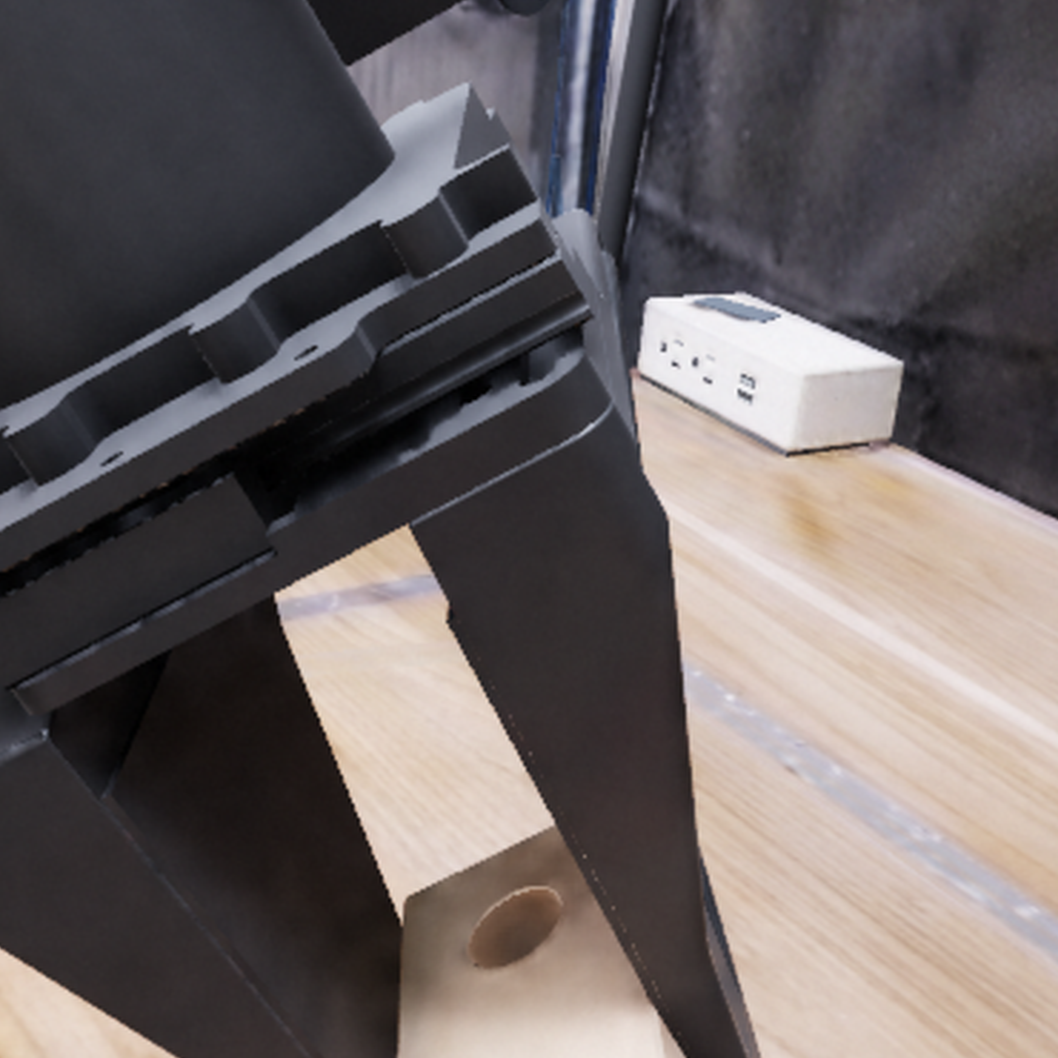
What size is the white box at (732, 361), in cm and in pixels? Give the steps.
Actual size ~ 15.3 cm
Edges: (643, 323), (891, 429)
Size in the image = sqrt((891 - 643)**2 + (429 - 323)**2) = 270 px
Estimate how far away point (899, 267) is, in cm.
98.1
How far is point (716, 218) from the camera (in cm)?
112.3
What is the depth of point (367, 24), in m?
0.261
